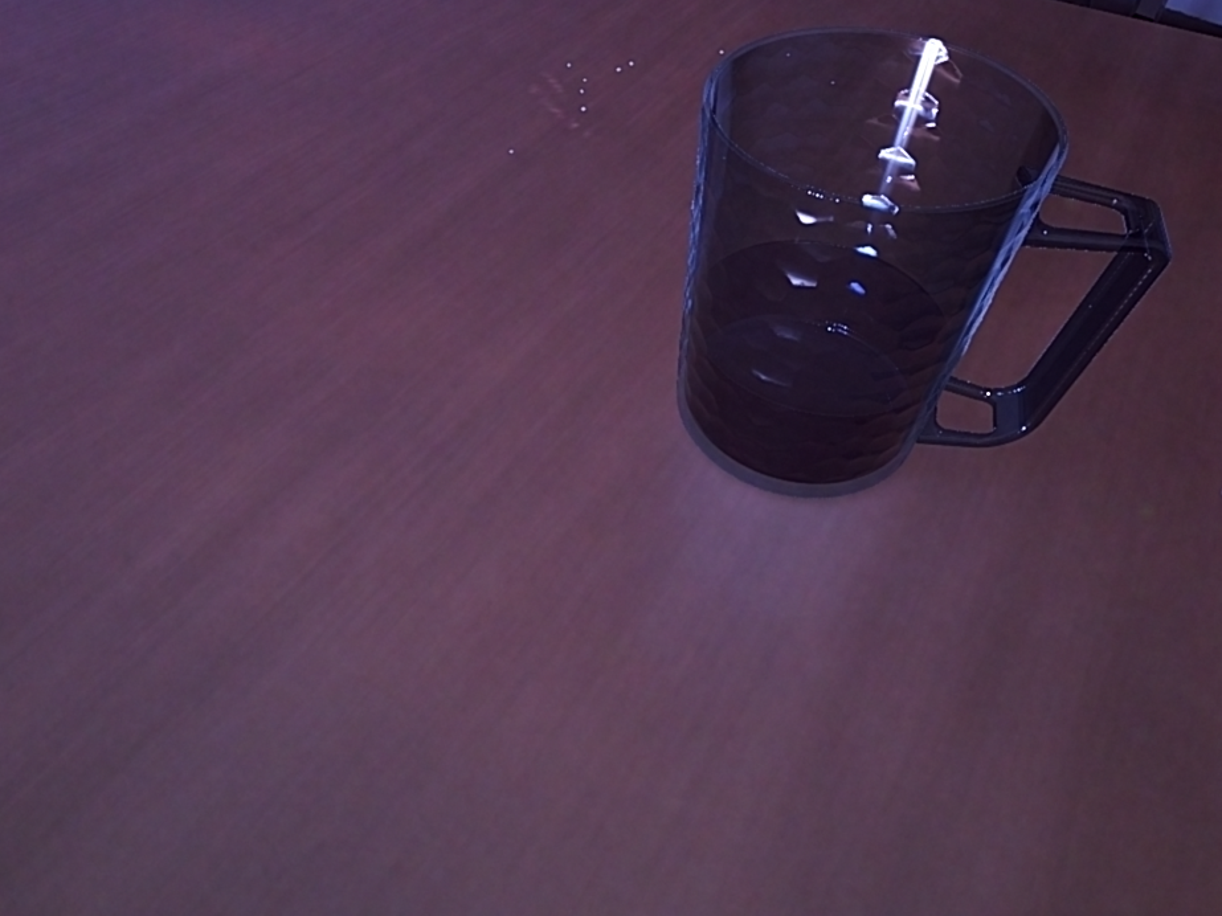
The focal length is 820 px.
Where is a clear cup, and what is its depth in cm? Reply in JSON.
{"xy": [863, 196], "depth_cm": 23.0}
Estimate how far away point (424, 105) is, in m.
0.363
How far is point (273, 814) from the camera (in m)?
0.172
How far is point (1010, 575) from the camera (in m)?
0.211
